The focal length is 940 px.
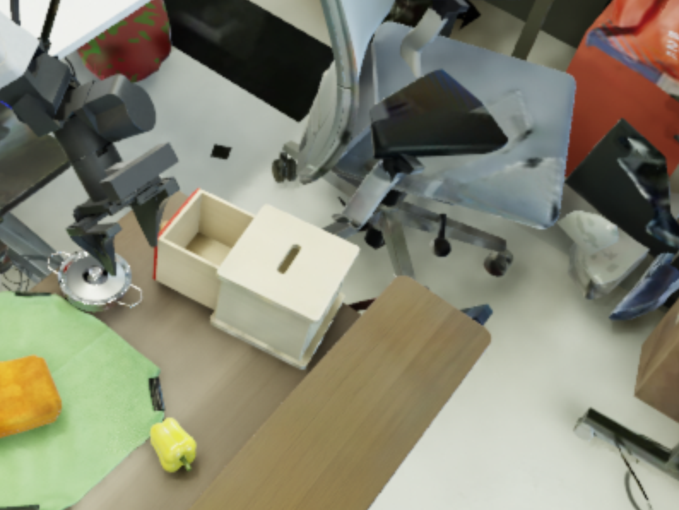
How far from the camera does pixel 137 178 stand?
104.0 cm

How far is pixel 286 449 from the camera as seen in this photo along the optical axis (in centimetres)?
105.6

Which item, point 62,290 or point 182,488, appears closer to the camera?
point 182,488

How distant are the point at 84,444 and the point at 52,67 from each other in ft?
1.497

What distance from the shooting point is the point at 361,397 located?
3.679 ft

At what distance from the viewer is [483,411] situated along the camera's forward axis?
2.142 meters

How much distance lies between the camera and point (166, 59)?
105.02 inches

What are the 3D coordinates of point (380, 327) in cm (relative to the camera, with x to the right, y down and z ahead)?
(5.1, 9.2, 119.3)

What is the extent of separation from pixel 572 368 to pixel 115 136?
4.962 ft

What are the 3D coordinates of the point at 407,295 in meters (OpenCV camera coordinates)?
(0.089, 0.053, 1.236)

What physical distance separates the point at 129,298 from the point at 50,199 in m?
1.071

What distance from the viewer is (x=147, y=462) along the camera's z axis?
3.762ft

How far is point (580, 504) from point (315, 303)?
110.2 centimetres

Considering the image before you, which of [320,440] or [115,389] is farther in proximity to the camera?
[115,389]

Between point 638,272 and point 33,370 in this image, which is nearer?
point 33,370

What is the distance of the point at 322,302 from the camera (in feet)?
3.993

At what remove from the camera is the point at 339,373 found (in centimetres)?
113.5

